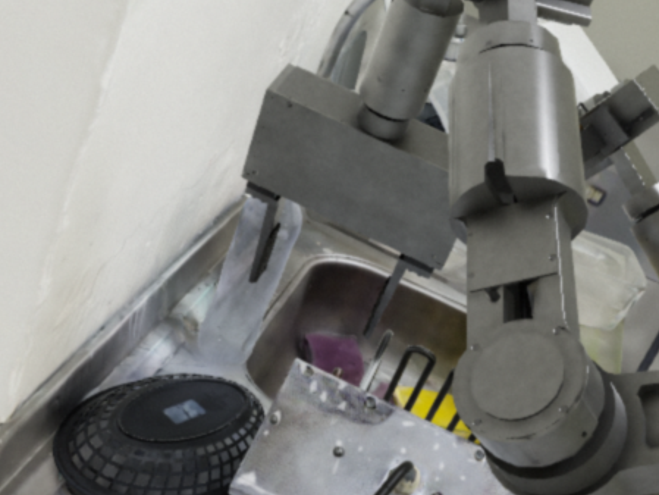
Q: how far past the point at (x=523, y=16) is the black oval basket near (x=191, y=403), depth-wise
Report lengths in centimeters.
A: 34.3 centimeters
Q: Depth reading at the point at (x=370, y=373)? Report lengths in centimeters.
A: 110.0 centimeters
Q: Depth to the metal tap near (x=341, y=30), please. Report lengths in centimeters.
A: 127.8 centimeters
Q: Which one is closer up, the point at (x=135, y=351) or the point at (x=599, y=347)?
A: The point at (x=135, y=351)
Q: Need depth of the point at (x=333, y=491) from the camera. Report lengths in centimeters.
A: 91.4 centimeters
